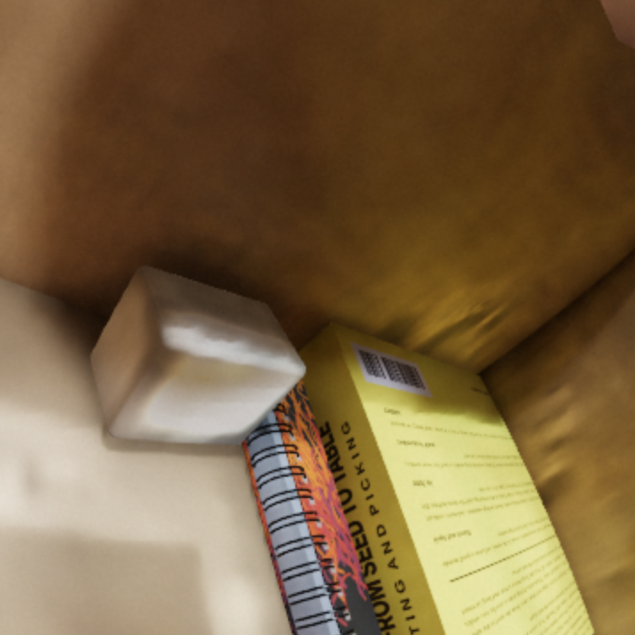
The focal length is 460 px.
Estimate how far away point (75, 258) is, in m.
0.14
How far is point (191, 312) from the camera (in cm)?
12.3
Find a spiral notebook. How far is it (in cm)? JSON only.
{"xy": [297, 523], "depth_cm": 13.8}
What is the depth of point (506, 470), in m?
0.20
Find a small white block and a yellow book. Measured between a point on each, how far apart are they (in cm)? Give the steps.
Small white block: at (226, 351), depth ≈ 12.0 cm
Yellow book: at (488, 566), depth ≈ 14.3 cm
Difference in the image plane ≈ 12.9 cm
Depth difference = 14.3 − 12.0 = 2.3 cm
Straight-line distance = √(difference in the image plane² + depth difference²) = √(12.9² + 2.3²) = 13.1 cm
